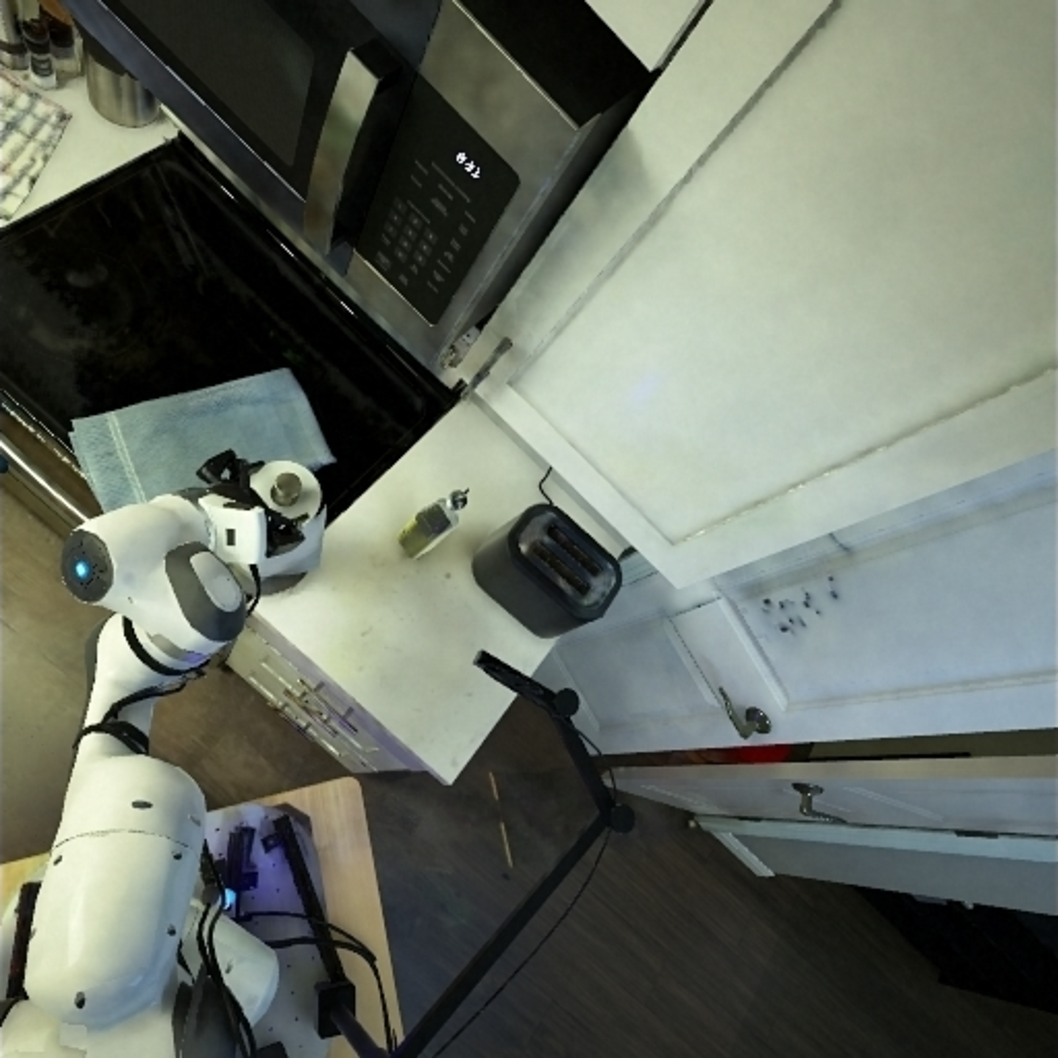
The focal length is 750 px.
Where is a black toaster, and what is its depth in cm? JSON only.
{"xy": [571, 565], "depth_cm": 137.6}
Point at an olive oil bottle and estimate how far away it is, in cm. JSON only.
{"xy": [422, 540], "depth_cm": 135.7}
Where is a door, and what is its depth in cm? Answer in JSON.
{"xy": [887, 792], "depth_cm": 153.1}
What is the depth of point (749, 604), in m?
1.523
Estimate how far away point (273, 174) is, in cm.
87.1
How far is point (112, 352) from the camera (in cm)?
133.5
